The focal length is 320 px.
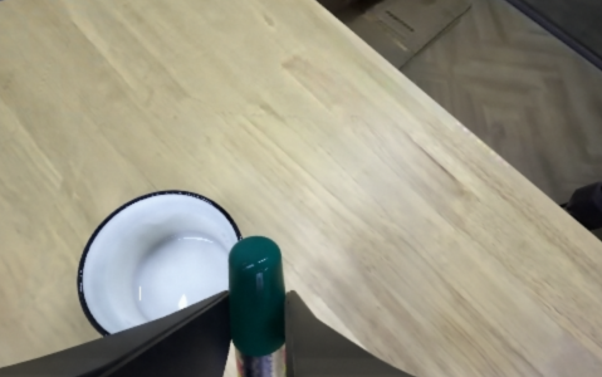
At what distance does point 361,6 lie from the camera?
4.816 feet

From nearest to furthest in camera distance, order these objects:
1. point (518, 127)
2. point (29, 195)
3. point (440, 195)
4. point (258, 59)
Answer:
point (29, 195) < point (440, 195) < point (258, 59) < point (518, 127)

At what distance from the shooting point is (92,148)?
1.000ft

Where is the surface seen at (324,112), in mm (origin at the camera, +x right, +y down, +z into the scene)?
(28, -88, 364)

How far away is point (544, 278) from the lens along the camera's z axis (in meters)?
0.327

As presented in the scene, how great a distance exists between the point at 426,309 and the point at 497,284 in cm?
8.1

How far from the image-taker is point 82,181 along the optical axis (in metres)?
0.292

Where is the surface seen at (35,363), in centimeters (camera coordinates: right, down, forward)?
(-3.3, 2.2, 4.0)

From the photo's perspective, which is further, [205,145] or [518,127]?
[518,127]

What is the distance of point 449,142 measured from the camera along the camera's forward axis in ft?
1.230

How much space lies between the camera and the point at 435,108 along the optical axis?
0.392 m

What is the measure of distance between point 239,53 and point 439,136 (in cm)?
25.7

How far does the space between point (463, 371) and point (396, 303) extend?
0.250ft

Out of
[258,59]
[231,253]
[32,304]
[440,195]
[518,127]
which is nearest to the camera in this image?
[231,253]

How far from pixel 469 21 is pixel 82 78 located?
69.61 inches

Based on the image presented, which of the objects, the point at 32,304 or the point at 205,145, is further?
the point at 205,145

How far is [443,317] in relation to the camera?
296 millimetres

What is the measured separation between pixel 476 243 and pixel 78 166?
0.397m

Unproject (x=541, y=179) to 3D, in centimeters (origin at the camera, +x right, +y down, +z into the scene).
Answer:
(93.5, -3.9, 125.2)

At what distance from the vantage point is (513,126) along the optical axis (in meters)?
1.337

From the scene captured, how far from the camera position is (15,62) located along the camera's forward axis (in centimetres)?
32.8

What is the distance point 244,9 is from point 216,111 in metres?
0.163

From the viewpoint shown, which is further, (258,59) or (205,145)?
(258,59)
